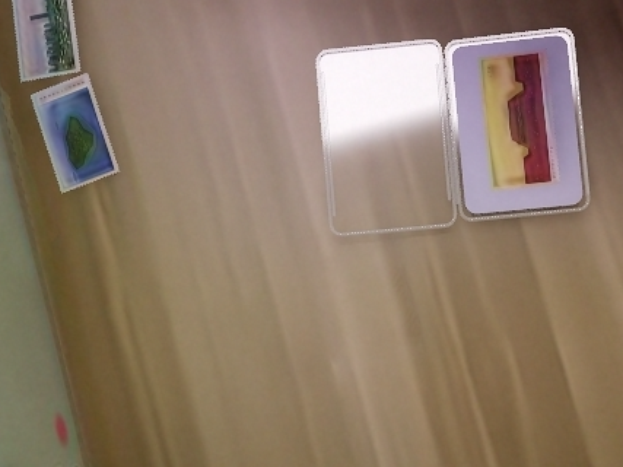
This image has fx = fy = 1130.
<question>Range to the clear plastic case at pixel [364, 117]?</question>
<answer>roughly 512 millimeters</answer>
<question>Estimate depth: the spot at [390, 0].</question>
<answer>roughly 518 millimeters</answer>
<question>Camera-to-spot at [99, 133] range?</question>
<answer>roughly 533 millimeters</answer>
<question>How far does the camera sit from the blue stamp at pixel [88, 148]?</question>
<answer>roughly 534 millimeters</answer>
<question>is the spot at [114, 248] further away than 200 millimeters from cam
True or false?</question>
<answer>true</answer>
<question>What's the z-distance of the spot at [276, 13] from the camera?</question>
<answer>roughly 526 millimeters</answer>
